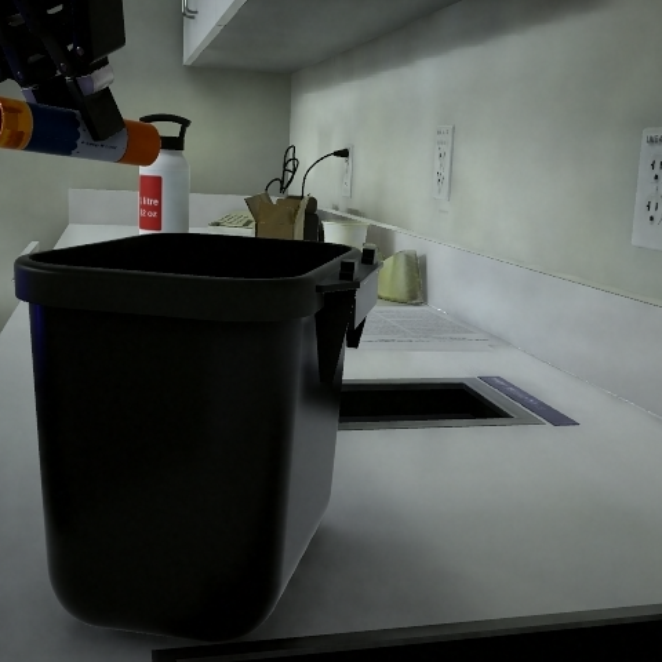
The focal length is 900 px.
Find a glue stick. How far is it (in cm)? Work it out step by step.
Location: (55, 130)
Edges: (48, 154), (56, 106)
Size in the image = √((56 − 48)² + (154 − 106)²) = 49 px
Physical size ≈ 2.7 cm
Distance from the camera = focal length × physical size ÷ size in the image = 900 × 2.7 ÷ 49 = 49.6 cm
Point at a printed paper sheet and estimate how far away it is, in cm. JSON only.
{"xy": [421, 323], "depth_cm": 121.8}
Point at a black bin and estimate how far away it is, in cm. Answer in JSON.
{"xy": [214, 360], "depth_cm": 35.4}
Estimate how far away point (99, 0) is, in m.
0.46
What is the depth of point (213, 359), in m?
0.35
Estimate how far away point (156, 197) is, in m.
1.62
